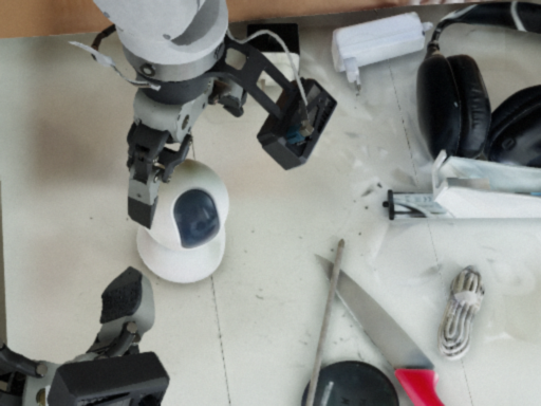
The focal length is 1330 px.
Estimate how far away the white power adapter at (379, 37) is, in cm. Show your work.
Physical size ~ 9.7 cm
Endpoints: (337, 71), (414, 11)
Size in the image = sqrt((414 - 337)**2 + (71 - 11)**2) = 98 px
Distance from the camera = focal length * physical size / size in the image = 1330 * 9.7 / 98 = 131.6 cm
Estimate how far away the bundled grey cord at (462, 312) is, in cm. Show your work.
Physical size ~ 2.7 cm
Endpoints: (445, 308), (475, 316)
Size in the image = sqrt((475 - 445)**2 + (316 - 308)**2) = 31 px
Distance from the camera = focal length * physical size / size in the image = 1330 * 2.7 / 31 = 115.8 cm
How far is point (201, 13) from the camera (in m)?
0.960
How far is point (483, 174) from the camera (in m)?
1.253
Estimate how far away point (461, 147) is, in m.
1.252
